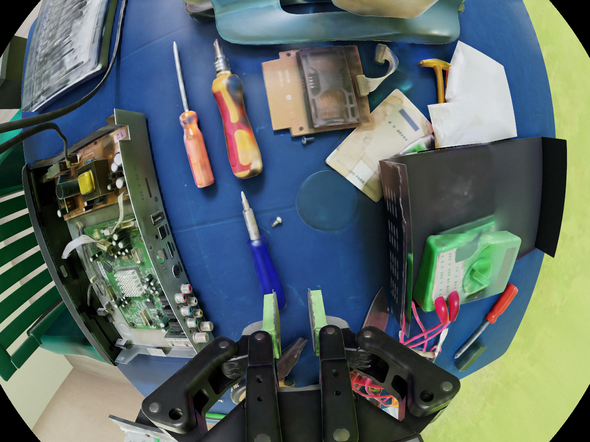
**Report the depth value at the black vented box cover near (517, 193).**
6.9 in

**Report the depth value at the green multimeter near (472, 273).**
6.4 in

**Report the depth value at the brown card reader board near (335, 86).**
5.6 in

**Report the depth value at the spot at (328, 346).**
3.8 in

